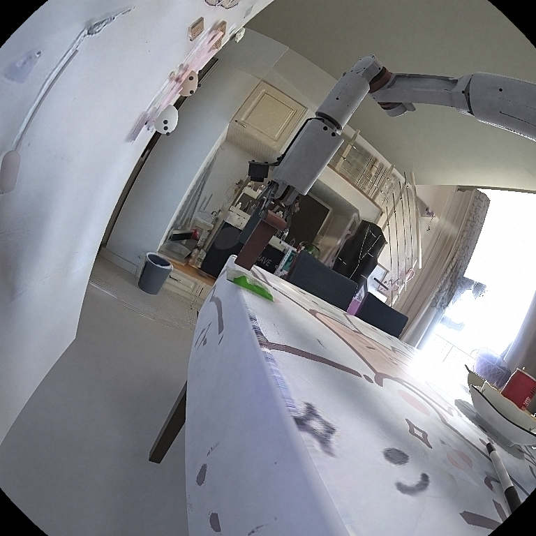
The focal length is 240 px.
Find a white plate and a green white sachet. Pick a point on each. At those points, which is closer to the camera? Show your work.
White plate: pixel (486, 415), depth ≈ 20.1 cm
Green white sachet: pixel (246, 283), depth ≈ 29.9 cm
Comparison: 20.1 < 29.9
Closer: white plate
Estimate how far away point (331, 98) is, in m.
0.23
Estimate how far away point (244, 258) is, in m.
0.27
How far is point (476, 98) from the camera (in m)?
0.11
